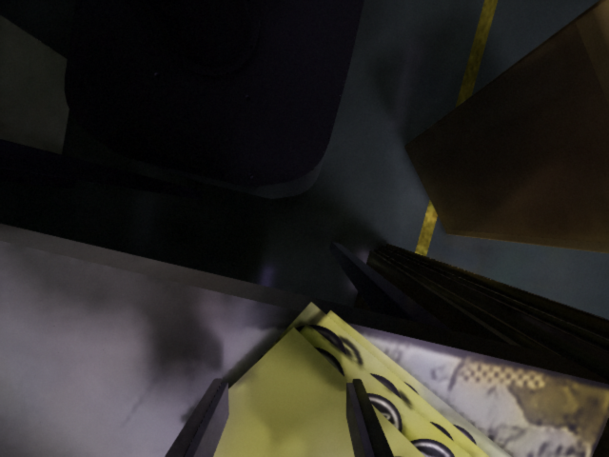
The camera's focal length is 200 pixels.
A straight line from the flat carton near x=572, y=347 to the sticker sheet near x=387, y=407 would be 0.190 m long.
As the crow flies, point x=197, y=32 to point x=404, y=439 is 0.546 m.
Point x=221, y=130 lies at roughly 0.430 m from the camera.
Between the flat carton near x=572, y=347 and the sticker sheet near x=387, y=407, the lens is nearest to the sticker sheet.
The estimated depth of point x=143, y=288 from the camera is 0.114 m.
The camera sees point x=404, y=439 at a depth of 0.111 m.
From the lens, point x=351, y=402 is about 0.087 m away.
